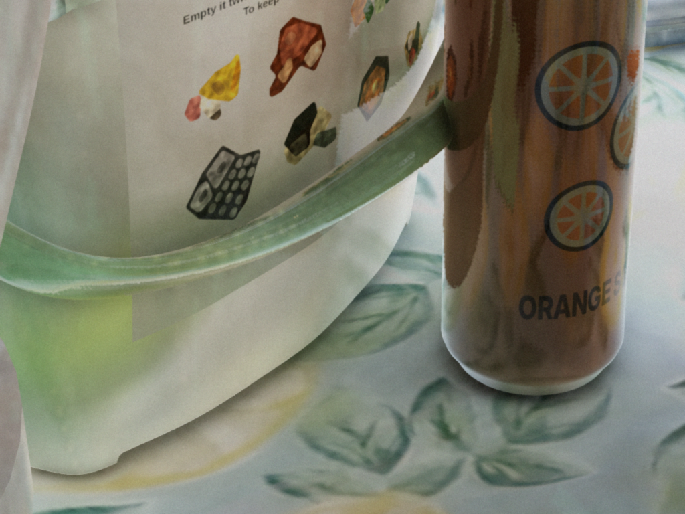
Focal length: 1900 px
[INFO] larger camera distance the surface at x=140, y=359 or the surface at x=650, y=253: The surface at x=650, y=253
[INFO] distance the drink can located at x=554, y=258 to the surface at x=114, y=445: 0.14m
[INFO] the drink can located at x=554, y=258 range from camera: 0.55m
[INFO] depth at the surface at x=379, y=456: 0.56m
